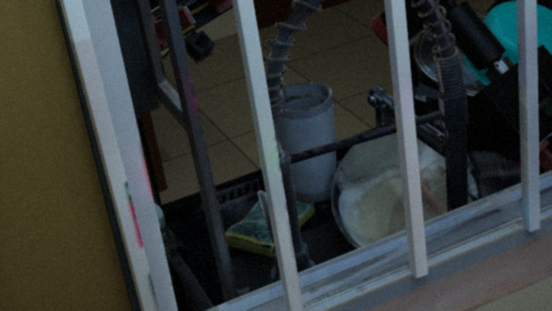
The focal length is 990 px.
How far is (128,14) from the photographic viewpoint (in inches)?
36.30

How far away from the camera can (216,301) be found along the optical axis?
4.038ft

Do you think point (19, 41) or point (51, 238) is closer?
point (19, 41)

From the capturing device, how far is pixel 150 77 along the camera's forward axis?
95.8 cm

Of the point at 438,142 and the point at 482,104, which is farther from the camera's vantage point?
the point at 482,104

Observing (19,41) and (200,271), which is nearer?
(19,41)

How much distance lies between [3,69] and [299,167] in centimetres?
78.6

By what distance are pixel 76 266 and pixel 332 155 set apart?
0.71 metres

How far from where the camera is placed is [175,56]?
2.741 feet

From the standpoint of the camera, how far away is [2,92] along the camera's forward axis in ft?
2.38

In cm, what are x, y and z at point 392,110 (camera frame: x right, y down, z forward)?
(13.9, -5.4, 118.6)

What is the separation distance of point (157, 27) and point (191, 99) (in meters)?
0.26

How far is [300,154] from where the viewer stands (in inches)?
39.45

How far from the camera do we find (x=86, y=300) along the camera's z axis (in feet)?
2.72

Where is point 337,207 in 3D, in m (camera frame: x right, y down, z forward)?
(0.091, 0.077, 1.451)

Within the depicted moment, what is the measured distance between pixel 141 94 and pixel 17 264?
237mm

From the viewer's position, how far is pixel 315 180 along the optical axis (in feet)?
4.84

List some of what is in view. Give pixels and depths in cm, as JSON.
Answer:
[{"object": "black tube", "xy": [457, 168], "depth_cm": 107.9}]
